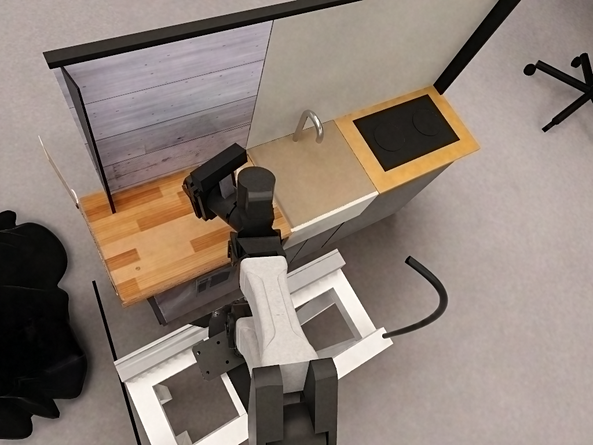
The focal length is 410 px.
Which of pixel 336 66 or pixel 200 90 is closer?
pixel 200 90

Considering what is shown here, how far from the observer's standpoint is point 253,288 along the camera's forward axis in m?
0.542

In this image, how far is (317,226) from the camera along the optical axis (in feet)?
3.385

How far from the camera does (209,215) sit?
72.2 cm

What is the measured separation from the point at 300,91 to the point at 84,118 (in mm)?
455

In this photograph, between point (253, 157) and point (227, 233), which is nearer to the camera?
point (227, 233)

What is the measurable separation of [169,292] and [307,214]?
0.375m

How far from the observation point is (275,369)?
1.431 feet

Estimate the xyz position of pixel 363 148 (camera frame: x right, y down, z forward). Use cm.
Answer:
(17.8, -19.8, 110.1)

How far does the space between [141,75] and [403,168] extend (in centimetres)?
71.2

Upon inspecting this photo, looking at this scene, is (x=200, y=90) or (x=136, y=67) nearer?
(x=136, y=67)

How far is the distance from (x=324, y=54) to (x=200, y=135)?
300 mm

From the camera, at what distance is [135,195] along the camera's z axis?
0.908 m

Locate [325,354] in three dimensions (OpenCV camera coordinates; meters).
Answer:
(0.085, 0.383, 1.201)

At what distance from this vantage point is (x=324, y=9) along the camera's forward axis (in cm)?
70.2

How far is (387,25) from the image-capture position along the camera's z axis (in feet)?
2.759

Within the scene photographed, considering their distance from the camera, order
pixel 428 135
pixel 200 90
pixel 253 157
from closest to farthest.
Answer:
pixel 200 90 < pixel 253 157 < pixel 428 135

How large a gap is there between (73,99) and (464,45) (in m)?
0.973

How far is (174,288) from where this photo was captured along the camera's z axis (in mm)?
964

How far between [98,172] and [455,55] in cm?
96.3

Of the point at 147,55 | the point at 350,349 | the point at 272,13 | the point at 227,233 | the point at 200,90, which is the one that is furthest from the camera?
the point at 227,233

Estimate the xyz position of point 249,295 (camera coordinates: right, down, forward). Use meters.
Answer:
(-0.064, 0.099, 0.563)

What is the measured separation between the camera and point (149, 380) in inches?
31.50
